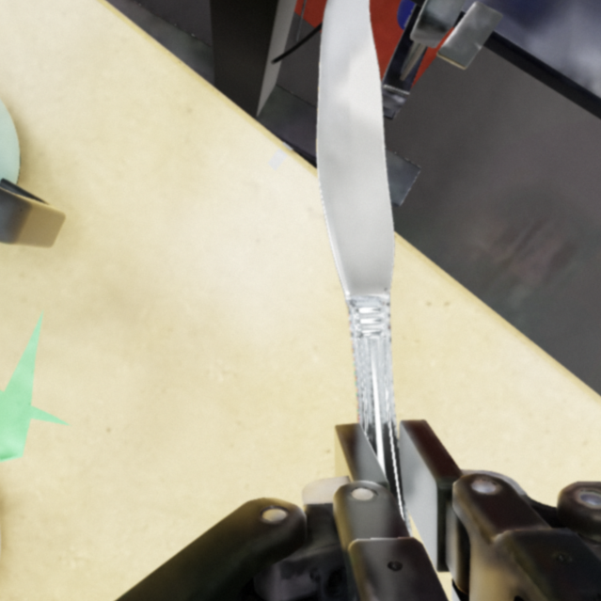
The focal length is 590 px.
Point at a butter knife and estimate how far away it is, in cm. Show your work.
Position in the image: (355, 181)
Edges: (331, 251), (394, 247)
Apparent size = √((394 − 331)² + (251 − 247)²) = 63 px
Physical size ≈ 1.9 cm
Distance = focal length × physical size / apparent size = 590 × 1.9 / 63 = 17.8 cm
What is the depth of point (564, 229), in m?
1.023
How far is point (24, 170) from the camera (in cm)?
28.7
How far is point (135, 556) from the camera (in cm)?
29.6
